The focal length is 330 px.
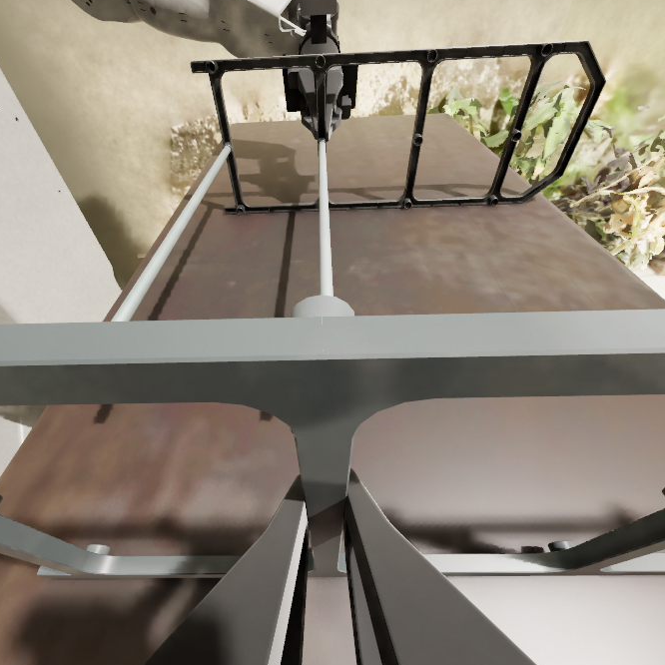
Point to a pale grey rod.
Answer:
(143, 287)

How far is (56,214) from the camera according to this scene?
39.8 centimetres

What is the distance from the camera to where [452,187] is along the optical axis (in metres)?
0.573

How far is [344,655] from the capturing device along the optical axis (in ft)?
0.502

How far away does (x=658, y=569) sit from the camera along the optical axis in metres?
0.166

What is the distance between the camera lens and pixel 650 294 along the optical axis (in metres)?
0.362

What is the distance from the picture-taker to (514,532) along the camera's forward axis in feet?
0.641

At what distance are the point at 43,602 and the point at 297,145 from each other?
82.6 centimetres

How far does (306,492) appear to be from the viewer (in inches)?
3.11

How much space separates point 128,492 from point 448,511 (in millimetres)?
211

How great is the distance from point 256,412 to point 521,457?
19.5 cm

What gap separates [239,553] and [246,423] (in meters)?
0.088

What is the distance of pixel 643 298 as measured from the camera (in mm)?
358

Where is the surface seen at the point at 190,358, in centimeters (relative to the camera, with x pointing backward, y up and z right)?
(-4.4, -0.4, -2.0)

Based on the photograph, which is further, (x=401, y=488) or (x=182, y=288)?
(x=182, y=288)

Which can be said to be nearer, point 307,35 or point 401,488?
point 401,488

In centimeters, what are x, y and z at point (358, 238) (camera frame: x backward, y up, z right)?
(-45.4, 12.5, 3.4)

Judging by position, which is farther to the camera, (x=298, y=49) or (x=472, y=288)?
(x=298, y=49)
